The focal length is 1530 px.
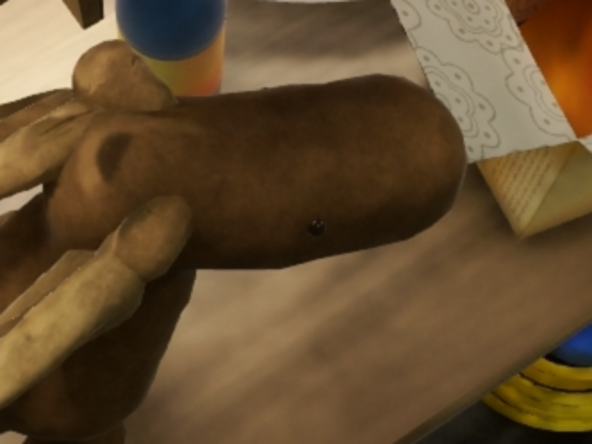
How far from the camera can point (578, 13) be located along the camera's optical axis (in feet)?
1.578

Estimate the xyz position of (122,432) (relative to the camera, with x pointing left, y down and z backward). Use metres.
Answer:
(0.045, 0.054, -0.391)

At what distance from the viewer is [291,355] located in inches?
18.44

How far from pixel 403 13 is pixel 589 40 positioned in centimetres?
8.8

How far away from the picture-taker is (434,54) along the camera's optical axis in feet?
1.326

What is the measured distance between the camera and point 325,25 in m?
0.509

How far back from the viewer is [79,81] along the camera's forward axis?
32.1 cm

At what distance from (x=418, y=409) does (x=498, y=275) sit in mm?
51

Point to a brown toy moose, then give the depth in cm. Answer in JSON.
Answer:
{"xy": [239, 166], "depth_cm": 31.5}

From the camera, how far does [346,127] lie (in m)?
0.326

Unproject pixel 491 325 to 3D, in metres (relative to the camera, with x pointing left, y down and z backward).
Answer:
(-0.060, 0.032, -0.477)

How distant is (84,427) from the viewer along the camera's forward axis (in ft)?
1.182

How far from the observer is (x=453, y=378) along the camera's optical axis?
0.470 m
